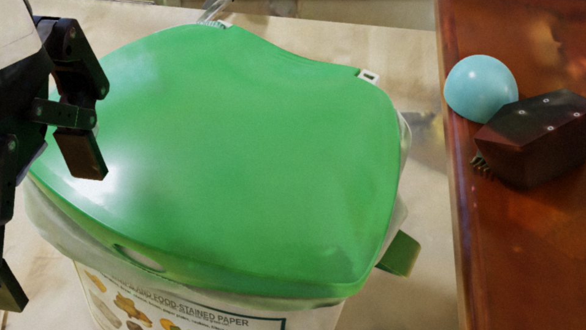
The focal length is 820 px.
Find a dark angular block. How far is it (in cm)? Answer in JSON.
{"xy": [521, 133], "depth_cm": 65.3}
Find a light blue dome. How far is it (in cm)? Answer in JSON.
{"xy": [491, 90], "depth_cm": 72.6}
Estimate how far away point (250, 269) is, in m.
0.51
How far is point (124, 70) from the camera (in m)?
0.62
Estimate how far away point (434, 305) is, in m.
0.76
